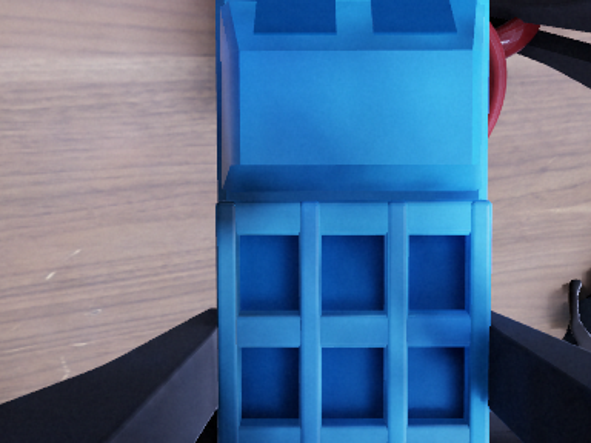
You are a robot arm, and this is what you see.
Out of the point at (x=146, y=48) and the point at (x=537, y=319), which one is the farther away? the point at (x=537, y=319)
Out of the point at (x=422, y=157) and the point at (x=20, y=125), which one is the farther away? the point at (x=20, y=125)
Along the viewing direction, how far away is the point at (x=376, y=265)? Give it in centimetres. around 8.9 cm
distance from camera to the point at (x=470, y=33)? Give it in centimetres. around 8.2 cm
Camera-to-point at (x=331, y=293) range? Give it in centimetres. around 9.0 cm
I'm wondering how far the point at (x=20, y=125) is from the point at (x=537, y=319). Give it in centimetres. around 37.5 cm
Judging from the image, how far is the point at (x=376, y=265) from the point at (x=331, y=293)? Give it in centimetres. around 0.6 cm
